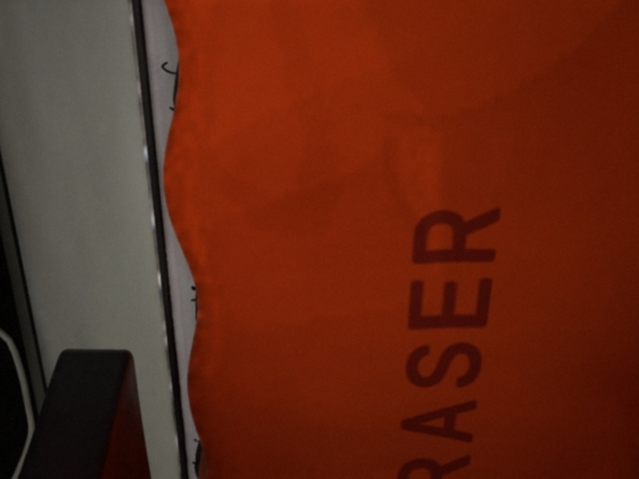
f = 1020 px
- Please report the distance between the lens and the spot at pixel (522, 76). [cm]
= 9.0
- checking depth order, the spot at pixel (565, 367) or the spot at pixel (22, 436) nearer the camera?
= spot at pixel (565, 367)
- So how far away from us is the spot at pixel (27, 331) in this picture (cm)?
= 113.8
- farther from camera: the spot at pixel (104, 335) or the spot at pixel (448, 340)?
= spot at pixel (104, 335)
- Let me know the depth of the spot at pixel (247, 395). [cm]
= 10.7
